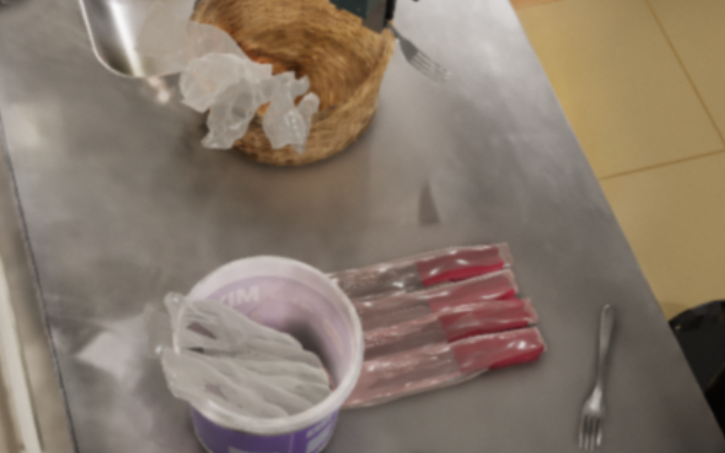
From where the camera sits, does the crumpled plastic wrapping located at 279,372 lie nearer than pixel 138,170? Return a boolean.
true
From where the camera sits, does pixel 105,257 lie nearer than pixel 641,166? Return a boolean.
true
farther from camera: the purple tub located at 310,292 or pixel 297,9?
pixel 297,9
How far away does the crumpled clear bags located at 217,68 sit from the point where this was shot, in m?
around 1.38m
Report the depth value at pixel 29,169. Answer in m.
around 1.48m
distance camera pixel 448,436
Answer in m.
around 1.35m
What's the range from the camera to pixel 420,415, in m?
around 1.36m
